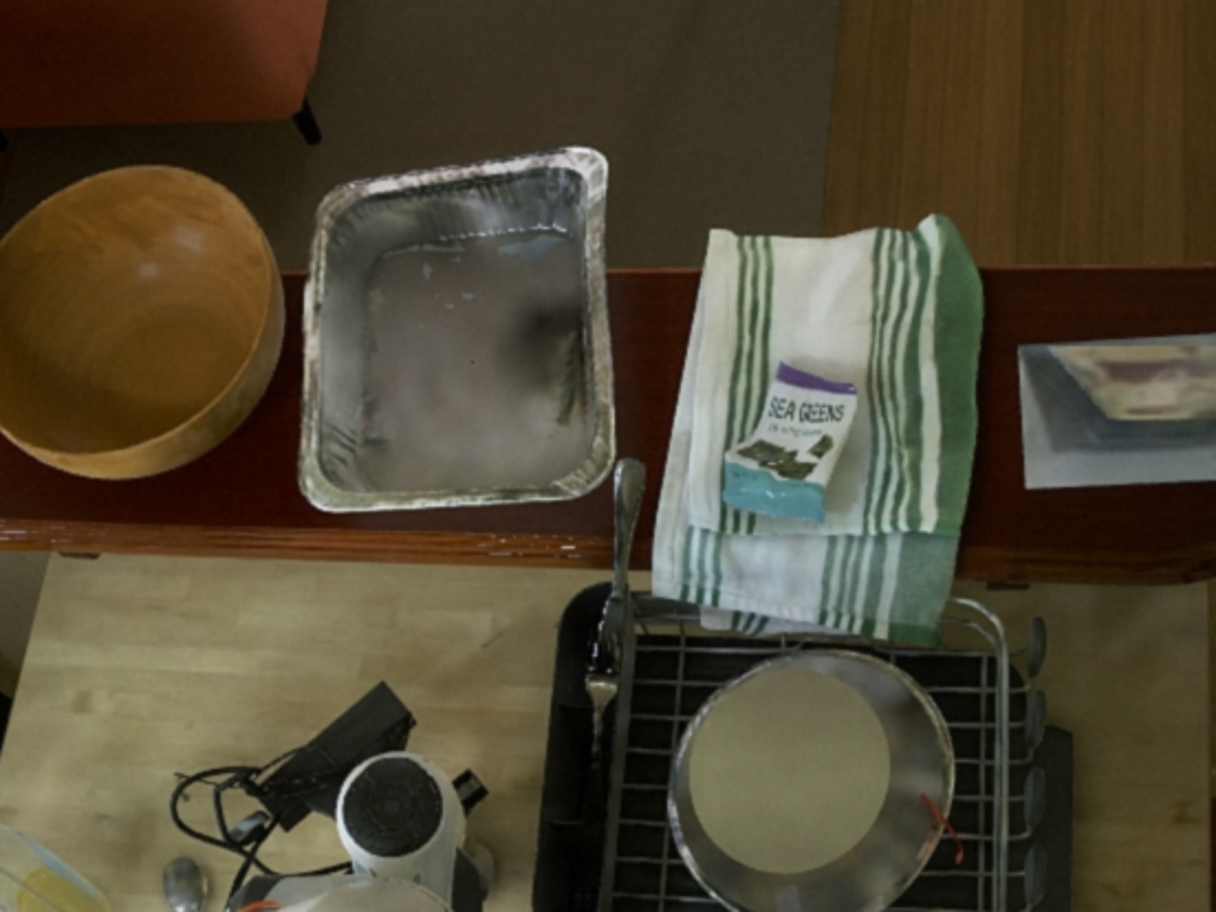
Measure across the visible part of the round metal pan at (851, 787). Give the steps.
Physical span ≈ 22.9 cm
Edge pixels: (667, 804), (953, 778)
Apparent span = √((953 - 667)² + (804 - 778)²) = 287 px
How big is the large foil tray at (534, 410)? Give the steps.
Physical span ≈ 26.8 cm
Edge pixels: (301, 334), (610, 325)
Apparent span = √((610 - 301)² + (334 - 325)²) = 309 px
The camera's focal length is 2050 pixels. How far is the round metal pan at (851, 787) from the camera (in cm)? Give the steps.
Distance = focal length × physical span / apparent span = 2050 × 22.9 / 287 = 163.6 cm
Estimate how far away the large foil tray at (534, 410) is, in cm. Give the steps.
Distance = focal length × physical span / apparent span = 2050 × 26.8 / 309 = 177.8 cm
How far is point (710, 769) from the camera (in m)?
1.613
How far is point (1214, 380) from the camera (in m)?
1.602
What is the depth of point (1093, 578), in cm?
158.4
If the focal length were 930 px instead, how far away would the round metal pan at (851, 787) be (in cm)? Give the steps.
Distance = focal length × physical span / apparent span = 930 × 22.9 / 287 = 74.2 cm
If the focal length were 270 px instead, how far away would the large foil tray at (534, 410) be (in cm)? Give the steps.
Distance = focal length × physical span / apparent span = 270 × 26.8 / 309 = 23.4 cm
